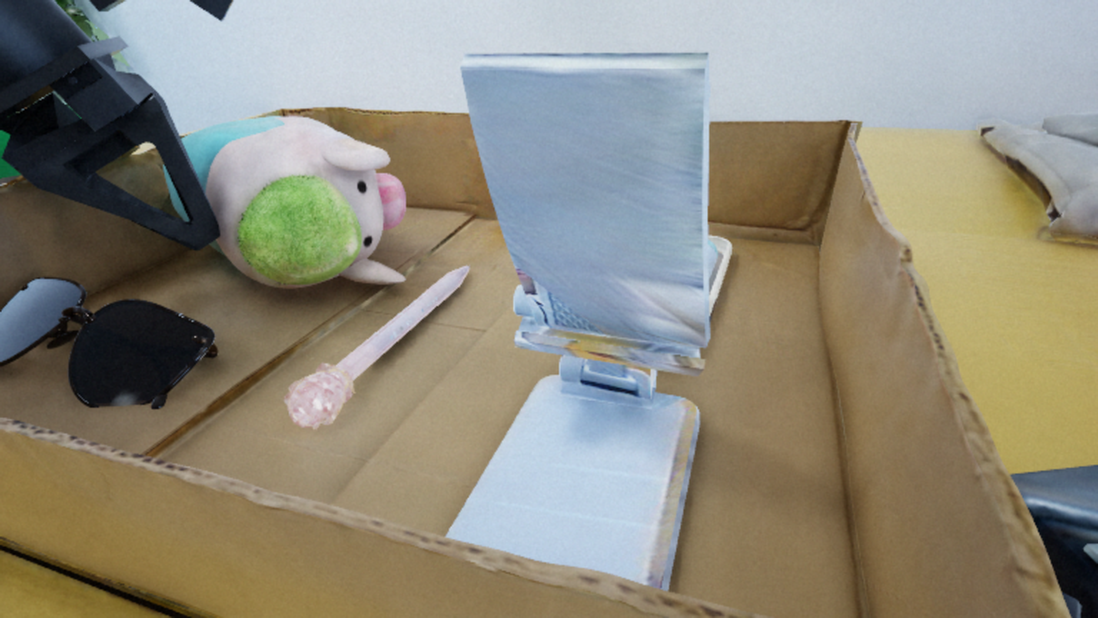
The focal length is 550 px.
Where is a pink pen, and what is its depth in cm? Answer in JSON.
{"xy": [332, 386], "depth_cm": 23.9}
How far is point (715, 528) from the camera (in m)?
0.18
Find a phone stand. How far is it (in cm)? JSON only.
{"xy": [564, 160], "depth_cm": 15.4}
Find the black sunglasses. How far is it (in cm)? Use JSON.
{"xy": [156, 352], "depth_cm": 25.9}
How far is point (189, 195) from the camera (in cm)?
29.7
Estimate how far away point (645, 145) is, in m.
0.14
